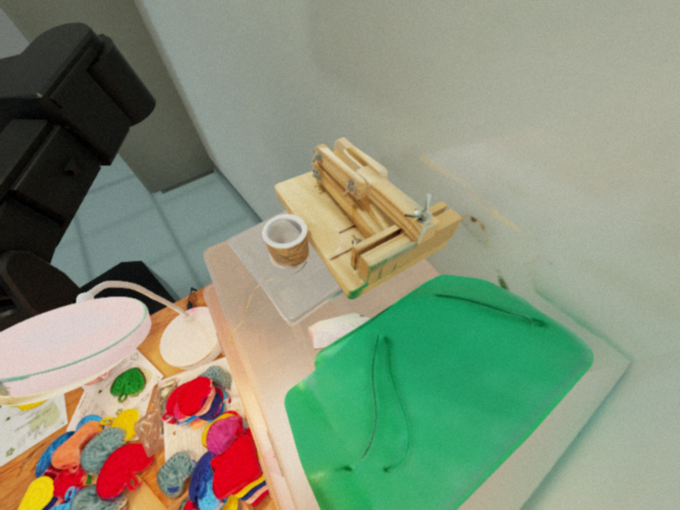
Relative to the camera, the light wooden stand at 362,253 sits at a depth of 10 inches.
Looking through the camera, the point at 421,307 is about 10 inches away.
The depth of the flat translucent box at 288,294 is 11 inches.
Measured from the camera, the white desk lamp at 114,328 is 7 inches away.
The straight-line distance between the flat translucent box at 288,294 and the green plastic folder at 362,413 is 5 inches.
